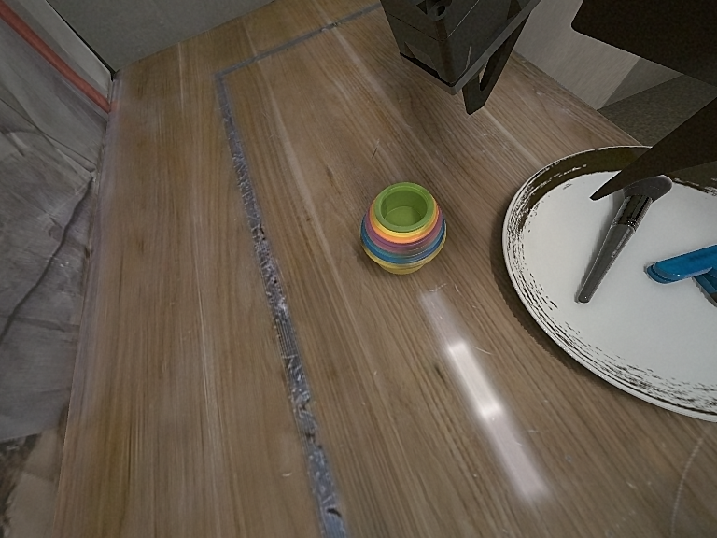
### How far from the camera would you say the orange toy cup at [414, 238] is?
roughly 19.0 cm

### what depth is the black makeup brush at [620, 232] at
roughly 21.6 cm

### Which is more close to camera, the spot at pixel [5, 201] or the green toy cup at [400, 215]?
the green toy cup at [400, 215]

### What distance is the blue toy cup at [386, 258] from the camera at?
roughly 21.1 cm

